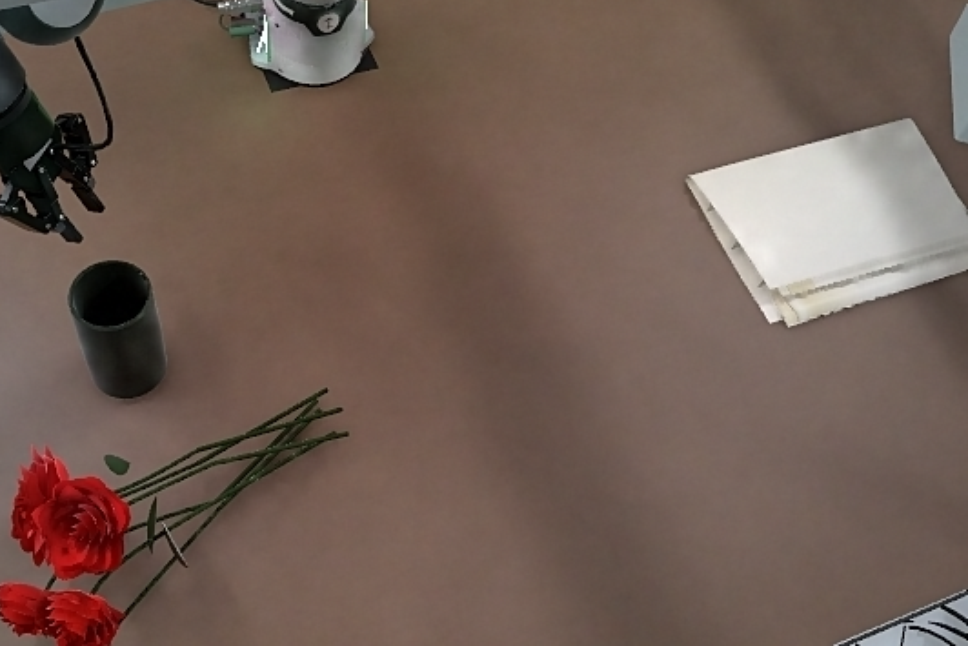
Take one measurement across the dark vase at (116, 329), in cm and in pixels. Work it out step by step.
Real span ≈ 9.2 cm
Endpoints: (78, 340), (160, 318)
Span in the image = √((160 - 78)² + (340 - 318)²) = 85 px
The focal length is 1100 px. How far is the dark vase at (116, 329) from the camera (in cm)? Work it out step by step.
Distance = focal length × real span / span in the image = 1100 × 9.2 / 85 = 119.1 cm
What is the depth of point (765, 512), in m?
1.304
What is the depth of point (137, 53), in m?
1.603
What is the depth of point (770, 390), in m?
1.391
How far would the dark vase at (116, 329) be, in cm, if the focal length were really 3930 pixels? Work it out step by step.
Distance = focal length × real span / span in the image = 3930 × 9.2 / 85 = 425.4 cm
